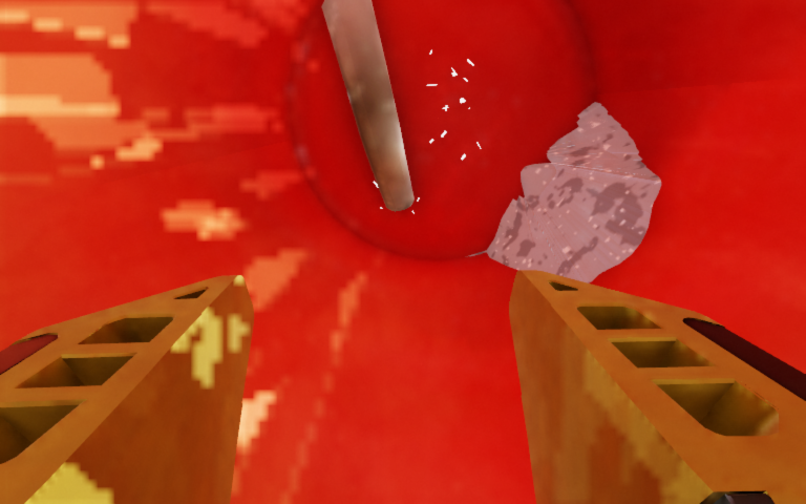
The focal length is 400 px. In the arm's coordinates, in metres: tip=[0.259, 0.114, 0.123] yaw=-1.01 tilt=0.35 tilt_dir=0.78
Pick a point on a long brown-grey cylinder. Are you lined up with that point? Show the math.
Long brown-grey cylinder: pixel (381, 109)
Spot straight below the gripper: (408, 163)
Offset right in the image ≈ -0.017 m
Offset up in the image ≈ 0.038 m
Image right, in the arm's axes = (cos(yaw), sin(yaw)) = (cos(-1.01), sin(-1.01)) = (0.532, -0.847)
Image up, in the arm's axes = (-sin(yaw), cos(yaw)) = (0.847, 0.532)
Move = offset right · image right + offset up · image up = -0.017 · (0.532, -0.847) + 0.038 · (0.847, 0.532) = (0.023, 0.035) m
New position = tip + move = (0.259, 0.114) + (0.023, 0.035) = (0.282, 0.149) m
Distance to move = √(0.023² + 0.035²) = 0.042 m
Lined up (within 0.02 m)? 0.042 ≥ 0.02, so no
